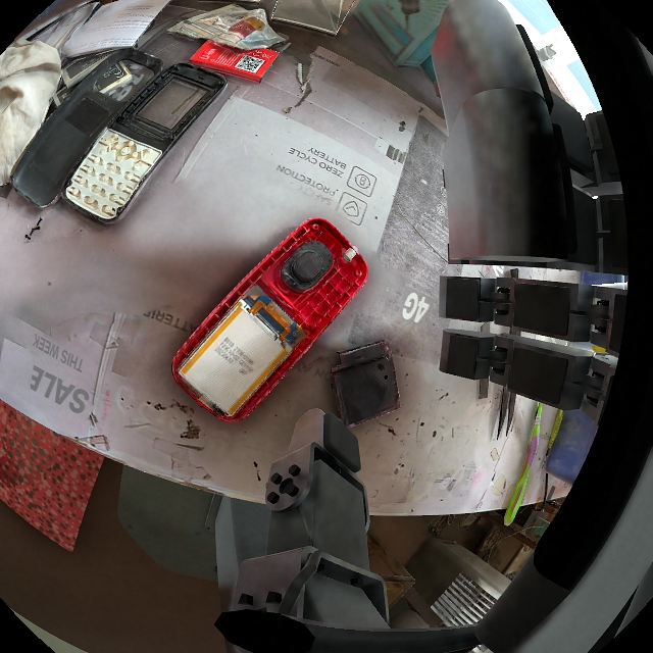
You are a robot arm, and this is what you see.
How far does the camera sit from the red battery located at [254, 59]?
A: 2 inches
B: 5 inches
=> B
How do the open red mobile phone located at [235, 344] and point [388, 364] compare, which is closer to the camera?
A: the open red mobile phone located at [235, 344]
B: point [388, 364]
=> A
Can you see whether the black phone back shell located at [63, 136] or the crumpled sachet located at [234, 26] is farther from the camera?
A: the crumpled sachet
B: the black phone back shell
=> A
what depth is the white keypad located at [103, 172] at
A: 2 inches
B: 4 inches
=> B
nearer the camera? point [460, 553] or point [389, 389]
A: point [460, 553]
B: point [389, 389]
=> B
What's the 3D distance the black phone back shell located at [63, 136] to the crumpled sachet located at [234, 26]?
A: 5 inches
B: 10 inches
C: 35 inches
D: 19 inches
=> A
